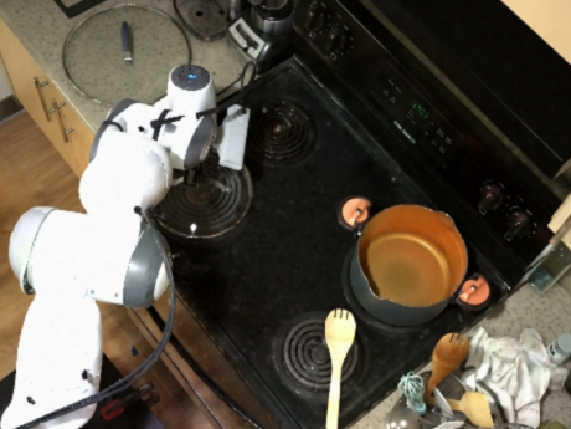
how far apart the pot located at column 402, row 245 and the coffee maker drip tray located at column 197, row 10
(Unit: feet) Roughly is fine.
3 feet.
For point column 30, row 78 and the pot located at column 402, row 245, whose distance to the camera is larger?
Point column 30, row 78.
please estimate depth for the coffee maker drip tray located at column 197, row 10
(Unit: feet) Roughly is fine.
7 feet.
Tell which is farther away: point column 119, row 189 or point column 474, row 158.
Point column 474, row 158.
